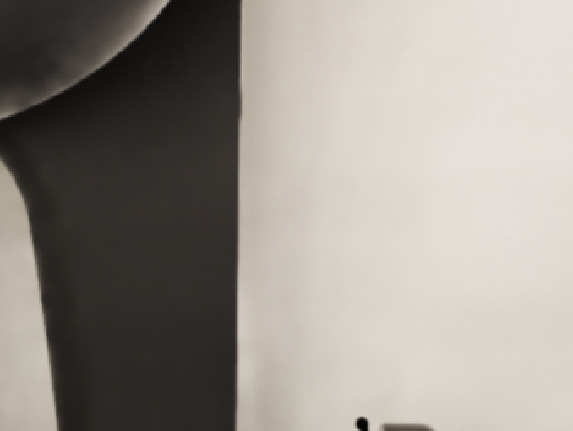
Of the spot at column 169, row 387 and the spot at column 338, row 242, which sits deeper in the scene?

The spot at column 338, row 242.

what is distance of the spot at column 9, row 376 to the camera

111 millimeters.

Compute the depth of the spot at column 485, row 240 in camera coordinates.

107 millimeters.

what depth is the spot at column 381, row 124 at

98 millimeters.

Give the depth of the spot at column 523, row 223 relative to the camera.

106 millimeters.

